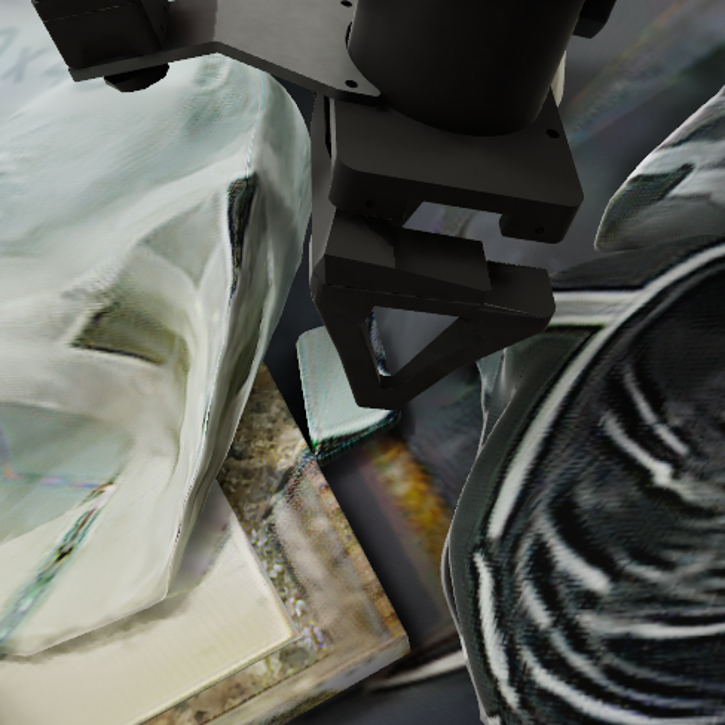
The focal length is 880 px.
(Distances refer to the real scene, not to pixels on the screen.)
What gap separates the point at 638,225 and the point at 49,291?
0.226 meters

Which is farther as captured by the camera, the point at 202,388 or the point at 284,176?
the point at 284,176

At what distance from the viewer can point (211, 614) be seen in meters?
0.286

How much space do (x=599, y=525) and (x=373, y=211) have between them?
103 mm

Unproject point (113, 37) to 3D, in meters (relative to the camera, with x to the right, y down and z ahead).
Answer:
(-0.061, -0.080, 0.228)

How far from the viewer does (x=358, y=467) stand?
0.336 m

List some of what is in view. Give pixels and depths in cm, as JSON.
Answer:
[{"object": "granite stone slab", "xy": [308, 560], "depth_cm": 29.5}]

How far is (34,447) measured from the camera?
0.334 m

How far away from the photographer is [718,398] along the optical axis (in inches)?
9.62

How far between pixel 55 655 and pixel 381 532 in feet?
0.372

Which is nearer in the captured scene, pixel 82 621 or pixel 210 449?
pixel 82 621

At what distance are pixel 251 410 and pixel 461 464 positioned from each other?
0.083 meters

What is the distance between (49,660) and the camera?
28.2 cm

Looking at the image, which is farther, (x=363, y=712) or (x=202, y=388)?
(x=202, y=388)

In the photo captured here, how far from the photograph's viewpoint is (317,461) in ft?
1.085

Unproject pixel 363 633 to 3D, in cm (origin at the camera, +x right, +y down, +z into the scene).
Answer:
(0.0, 8.6, 27.6)

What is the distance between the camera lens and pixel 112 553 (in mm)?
300

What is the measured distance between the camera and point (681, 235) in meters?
0.335
